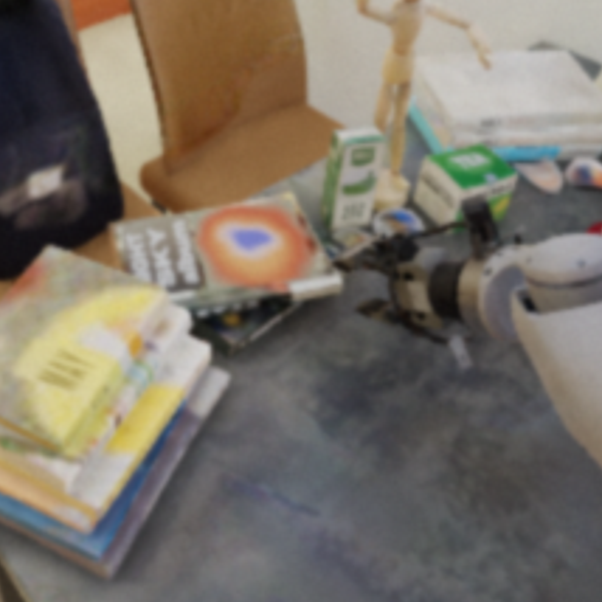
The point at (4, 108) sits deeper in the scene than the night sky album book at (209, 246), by 256 mm.
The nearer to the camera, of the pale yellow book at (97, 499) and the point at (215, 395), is the pale yellow book at (97, 499).
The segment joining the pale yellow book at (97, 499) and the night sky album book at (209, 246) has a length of 353 mm.
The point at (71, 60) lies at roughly 1278 mm from the camera.
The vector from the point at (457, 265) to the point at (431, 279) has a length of 28 mm.
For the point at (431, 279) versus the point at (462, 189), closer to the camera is the point at (431, 279).
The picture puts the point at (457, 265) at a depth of 802 mm.
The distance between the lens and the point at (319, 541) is 786 mm.
